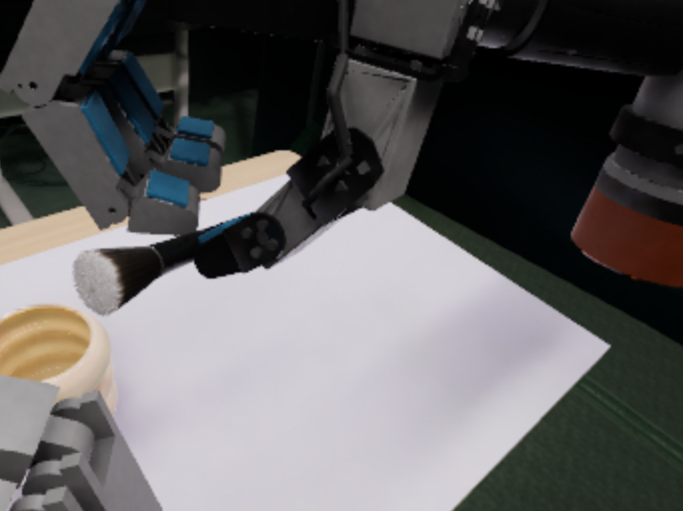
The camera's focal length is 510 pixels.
Can you tell if the spot at pixel (3, 441) is closer to the camera than the black makeup brush seen at (95, 269)?
Answer:
yes
Compute the depth of the spot at pixel (361, 193) in camera coordinates.
Answer:
16.3 cm
Does the spot at pixel (101, 457) appear deeper in the image than the spot at pixel (25, 467)?
Answer:
yes
Determine whether the spot at pixel (367, 59) is located at a distance greater than 20 cm from the camera.
Answer:
no
Camera distance of the spot at pixel (675, 247)?
Answer:
28.3 cm
What distance is the spot at pixel (271, 253) from the camera at?
Answer:
18.6 cm
